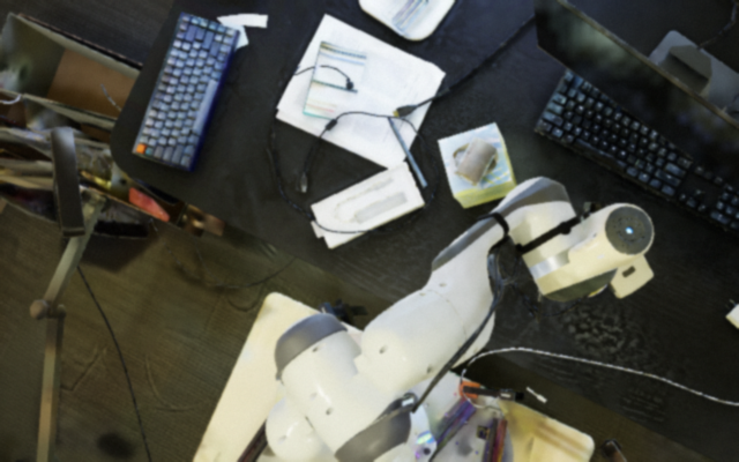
Q: Depth to the white long box at x=363, y=207, please. Answer in feet. Digits only.
A: 7.4
Q: the depth at the white papers at x=382, y=74 (feet)? Digits only.
A: 7.6
Q: Roughly how much farther back than the black monitor at x=676, y=105 is point x=218, y=434 (feet)? Digits only.
A: 1.3
Q: Is the striped card at x=326, y=96 more than 6 feet from where the picture was taken?
A: yes
Q: Estimate how far from the lens the keyboard at x=176, y=88 is. Answer in feet. Digits only.
A: 7.7
Q: How far away from the viewer does point x=27, y=134 sit (feet)? Digits only.
A: 9.8
